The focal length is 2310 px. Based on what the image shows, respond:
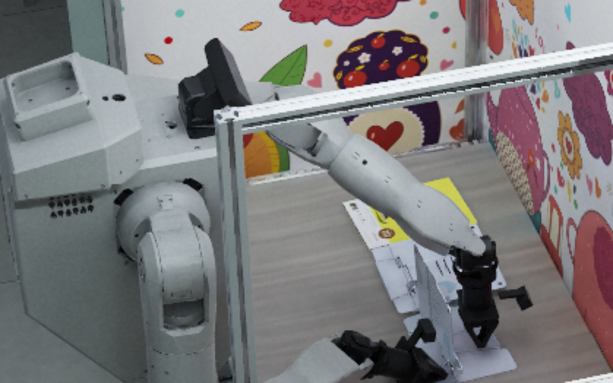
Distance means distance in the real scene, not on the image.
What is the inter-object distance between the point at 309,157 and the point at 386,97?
3.298ft

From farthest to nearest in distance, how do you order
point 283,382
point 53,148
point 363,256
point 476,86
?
point 363,256
point 283,382
point 53,148
point 476,86

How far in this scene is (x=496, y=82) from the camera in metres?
3.455

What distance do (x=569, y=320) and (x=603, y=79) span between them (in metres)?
0.593

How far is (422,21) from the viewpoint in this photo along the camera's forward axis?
16.066ft

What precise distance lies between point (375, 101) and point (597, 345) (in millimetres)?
1264

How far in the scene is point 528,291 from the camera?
4.644 m

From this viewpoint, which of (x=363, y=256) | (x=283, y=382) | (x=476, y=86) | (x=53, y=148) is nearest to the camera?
(x=476, y=86)

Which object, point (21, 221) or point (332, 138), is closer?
point (21, 221)

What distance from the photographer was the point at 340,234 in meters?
4.804

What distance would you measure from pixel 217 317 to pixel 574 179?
83.3 cm

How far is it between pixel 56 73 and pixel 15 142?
15.1 cm

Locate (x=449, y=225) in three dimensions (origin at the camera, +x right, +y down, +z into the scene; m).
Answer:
(0.269, 0.065, 4.344)

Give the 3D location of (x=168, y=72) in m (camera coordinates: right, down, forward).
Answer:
(-0.285, -0.248, 4.813)

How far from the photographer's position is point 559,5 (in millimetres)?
4380

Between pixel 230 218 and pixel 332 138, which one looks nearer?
pixel 230 218

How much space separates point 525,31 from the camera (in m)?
4.628

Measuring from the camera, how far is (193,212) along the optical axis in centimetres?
383.5

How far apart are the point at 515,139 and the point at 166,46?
75.4 cm

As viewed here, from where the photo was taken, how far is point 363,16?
485.2 centimetres

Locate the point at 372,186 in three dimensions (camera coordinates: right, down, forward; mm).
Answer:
(124, -10, 4360)

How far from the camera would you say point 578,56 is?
136.46 inches

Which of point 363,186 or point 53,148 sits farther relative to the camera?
point 363,186
